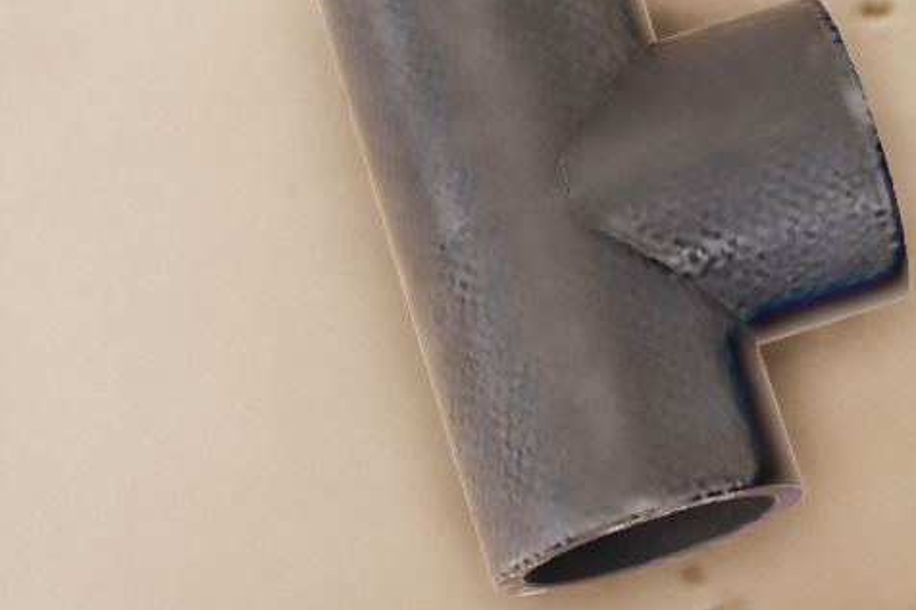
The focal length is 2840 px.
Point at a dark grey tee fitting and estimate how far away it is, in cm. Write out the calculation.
Pixel: (472, 68)
Endpoints: (400, 278), (879, 134)
Size in pixels = √((879 - 400)² + (278 - 134)²) = 500 px
Physical size ≈ 5.1 cm
Depth = focal length × physical size / size in pixels = 2840 × 5.1 / 500 = 29.0 cm
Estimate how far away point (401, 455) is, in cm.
31.1
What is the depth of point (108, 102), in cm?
32.0
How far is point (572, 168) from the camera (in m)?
0.284
